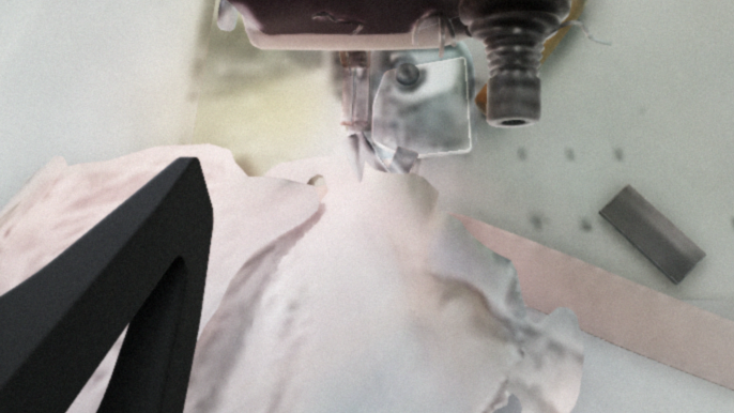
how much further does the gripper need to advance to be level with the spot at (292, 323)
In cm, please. ~5.2cm.
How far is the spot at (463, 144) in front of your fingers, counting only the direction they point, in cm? ~12.3cm.
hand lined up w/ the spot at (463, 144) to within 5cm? No.
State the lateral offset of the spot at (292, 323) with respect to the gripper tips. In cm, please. 5.6cm to the left.
